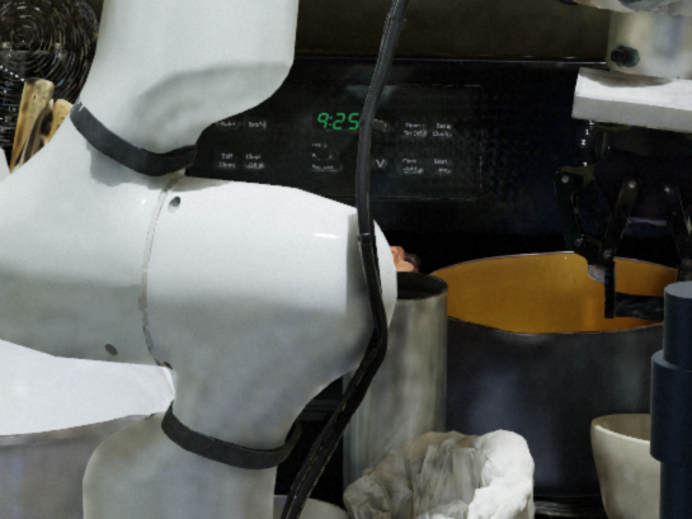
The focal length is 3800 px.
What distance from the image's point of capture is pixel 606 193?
268.6 centimetres

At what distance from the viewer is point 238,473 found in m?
2.172

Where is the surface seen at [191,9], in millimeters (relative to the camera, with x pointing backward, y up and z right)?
(-2132, 140, -87)

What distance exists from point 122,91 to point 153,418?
0.199 m

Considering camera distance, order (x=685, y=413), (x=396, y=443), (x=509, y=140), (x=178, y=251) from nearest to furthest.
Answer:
(x=685, y=413), (x=178, y=251), (x=396, y=443), (x=509, y=140)

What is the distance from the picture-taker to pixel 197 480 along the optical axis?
2.165 meters

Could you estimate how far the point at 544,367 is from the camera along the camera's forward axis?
9.209 ft

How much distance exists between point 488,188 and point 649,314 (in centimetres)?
36.7

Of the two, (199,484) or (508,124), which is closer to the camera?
(199,484)

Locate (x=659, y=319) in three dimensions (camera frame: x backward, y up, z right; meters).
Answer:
(-2.703, -0.042, 0.223)

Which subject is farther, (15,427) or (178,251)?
(15,427)

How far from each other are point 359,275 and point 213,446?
0.130 m

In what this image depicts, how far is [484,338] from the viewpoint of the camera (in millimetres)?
2819

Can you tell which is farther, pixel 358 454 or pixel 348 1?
pixel 348 1

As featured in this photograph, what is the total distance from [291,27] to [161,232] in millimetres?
142

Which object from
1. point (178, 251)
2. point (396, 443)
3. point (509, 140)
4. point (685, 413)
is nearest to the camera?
point (685, 413)

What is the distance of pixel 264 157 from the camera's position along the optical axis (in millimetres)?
3054

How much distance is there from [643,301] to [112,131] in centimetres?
66.2

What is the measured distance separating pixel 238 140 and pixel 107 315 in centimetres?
91.7

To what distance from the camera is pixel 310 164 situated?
305.0 cm

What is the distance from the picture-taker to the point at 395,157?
119.87 inches

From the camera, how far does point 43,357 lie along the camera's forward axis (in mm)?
2813

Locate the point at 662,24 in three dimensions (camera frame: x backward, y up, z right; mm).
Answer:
(-2620, 162, 218)
